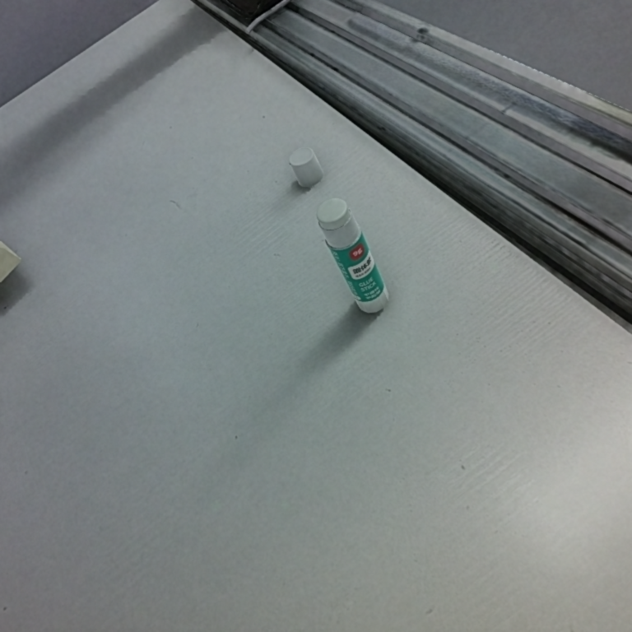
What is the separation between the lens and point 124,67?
0.634 meters

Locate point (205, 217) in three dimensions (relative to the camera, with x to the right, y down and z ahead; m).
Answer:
(-0.086, -0.076, 0.436)

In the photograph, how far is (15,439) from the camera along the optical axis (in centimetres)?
37.7

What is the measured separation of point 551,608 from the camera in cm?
22.4

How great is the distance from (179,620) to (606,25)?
46.1cm

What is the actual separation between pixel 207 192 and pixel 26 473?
0.241m

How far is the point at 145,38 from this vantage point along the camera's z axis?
25.91 inches

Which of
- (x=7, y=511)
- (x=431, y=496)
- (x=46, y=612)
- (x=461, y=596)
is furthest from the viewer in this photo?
(x=7, y=511)

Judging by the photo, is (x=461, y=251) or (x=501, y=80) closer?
(x=461, y=251)

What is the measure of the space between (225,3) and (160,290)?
13.63 inches

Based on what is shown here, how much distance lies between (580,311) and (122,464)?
10.63 inches

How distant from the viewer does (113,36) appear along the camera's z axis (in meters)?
0.693

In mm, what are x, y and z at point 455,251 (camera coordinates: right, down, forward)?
(83, -38, 336)

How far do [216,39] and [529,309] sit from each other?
1.530 ft

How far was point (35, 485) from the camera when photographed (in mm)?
349

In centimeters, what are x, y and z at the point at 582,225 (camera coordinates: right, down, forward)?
(14.6, -5.0, 31.0)

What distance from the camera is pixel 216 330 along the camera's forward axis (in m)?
0.368

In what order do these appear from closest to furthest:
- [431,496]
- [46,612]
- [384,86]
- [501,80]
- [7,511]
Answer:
[431,496] < [46,612] < [7,511] < [501,80] < [384,86]

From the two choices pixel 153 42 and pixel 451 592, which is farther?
pixel 153 42

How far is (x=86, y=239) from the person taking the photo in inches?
18.71

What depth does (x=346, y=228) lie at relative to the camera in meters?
0.276

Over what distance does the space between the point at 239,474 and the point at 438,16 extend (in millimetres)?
406

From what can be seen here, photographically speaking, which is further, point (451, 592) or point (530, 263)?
point (530, 263)
